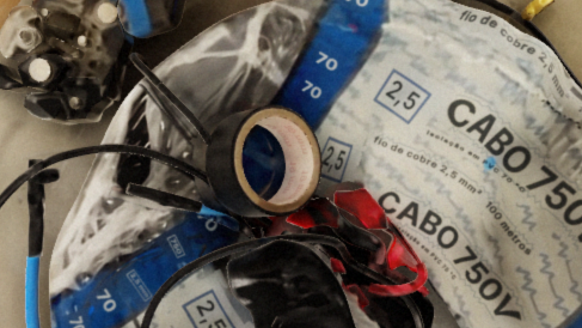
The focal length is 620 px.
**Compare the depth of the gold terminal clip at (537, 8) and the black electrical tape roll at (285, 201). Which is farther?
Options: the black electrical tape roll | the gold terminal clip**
the gold terminal clip

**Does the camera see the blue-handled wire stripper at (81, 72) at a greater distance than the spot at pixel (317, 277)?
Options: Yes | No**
Yes

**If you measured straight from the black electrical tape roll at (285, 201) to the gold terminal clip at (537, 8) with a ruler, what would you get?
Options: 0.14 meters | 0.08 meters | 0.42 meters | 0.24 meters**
0.14 meters

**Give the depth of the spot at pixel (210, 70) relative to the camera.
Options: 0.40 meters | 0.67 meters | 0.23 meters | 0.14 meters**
0.23 meters

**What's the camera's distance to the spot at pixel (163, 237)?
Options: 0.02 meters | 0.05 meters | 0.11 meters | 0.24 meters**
0.24 meters

